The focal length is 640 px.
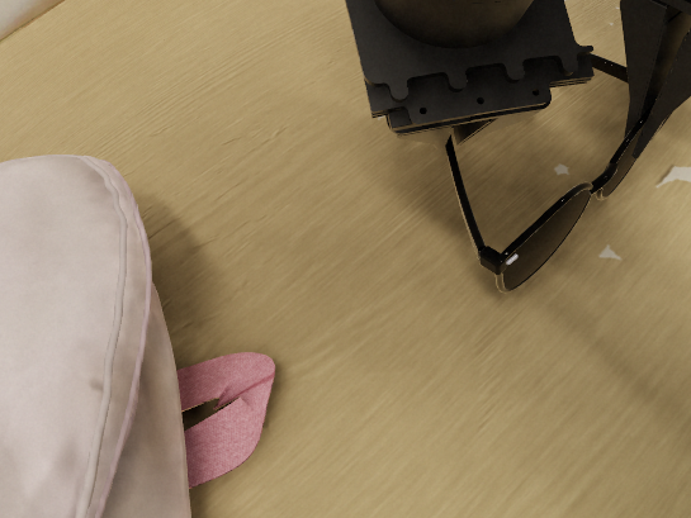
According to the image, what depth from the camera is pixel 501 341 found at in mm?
278

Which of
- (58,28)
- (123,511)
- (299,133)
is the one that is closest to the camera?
(123,511)

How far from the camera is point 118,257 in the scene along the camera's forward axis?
0.224 metres

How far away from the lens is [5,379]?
19.4 cm

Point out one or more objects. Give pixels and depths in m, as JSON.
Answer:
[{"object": "dark glasses", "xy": [538, 246], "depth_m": 0.257}]

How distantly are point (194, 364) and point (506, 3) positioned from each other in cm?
21.3

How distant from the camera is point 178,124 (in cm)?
39.6

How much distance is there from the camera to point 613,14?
0.407 meters

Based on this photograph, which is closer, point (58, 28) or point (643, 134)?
point (643, 134)

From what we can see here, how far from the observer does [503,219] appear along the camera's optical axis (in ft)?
1.038

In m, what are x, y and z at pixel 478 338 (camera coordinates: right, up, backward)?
(0.060, -0.035, -0.281)

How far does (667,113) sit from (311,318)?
0.191 meters

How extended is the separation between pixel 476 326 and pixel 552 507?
0.292 ft

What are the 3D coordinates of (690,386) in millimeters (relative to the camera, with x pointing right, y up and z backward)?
(155, -53, -252)

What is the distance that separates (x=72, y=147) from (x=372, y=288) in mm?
240

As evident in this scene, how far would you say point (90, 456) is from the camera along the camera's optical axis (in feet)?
0.555

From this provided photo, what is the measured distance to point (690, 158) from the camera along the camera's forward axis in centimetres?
32.4

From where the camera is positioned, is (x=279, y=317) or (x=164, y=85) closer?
(x=279, y=317)
